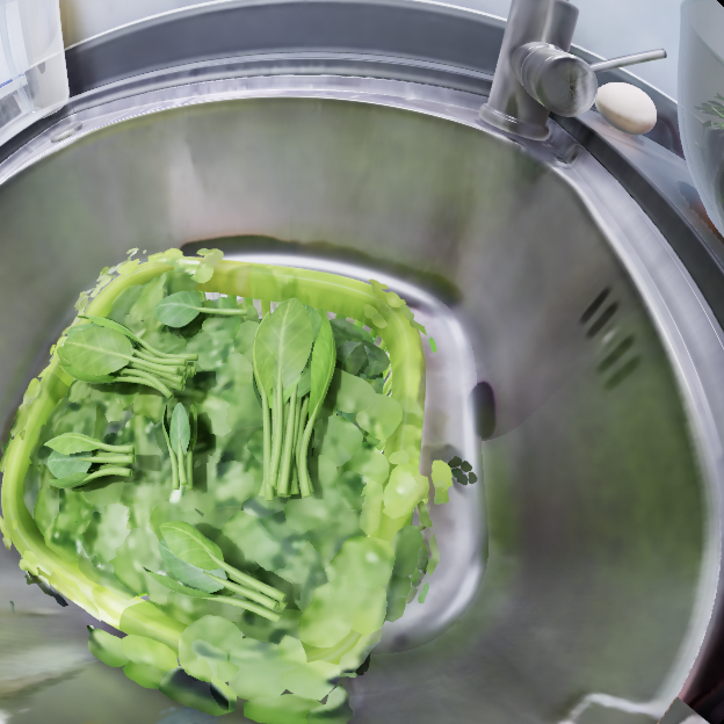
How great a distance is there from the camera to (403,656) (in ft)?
0.50

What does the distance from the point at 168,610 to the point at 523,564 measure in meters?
0.19

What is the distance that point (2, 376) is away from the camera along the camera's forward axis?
0.19 metres

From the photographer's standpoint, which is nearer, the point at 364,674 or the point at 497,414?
the point at 364,674

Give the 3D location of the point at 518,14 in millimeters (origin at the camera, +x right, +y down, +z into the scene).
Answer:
(96, -211, 123)

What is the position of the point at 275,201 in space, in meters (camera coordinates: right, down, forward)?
(-0.079, -0.148, 0.294)

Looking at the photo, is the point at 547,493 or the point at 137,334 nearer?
the point at 547,493

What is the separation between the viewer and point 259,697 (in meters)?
0.09

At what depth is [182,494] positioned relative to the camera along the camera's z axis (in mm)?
143

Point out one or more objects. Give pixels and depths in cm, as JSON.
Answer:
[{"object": "egg", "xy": [641, 120], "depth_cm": 15.6}, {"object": "steel tap lever", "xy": [559, 87], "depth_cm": 12.2}]

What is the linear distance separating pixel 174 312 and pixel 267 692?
19.4cm

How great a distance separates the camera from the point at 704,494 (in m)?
0.07

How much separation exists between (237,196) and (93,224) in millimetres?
152

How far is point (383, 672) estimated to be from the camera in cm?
14.0

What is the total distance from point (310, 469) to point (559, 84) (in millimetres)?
230

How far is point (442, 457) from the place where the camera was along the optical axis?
0.24 meters

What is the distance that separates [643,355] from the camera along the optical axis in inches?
4.33
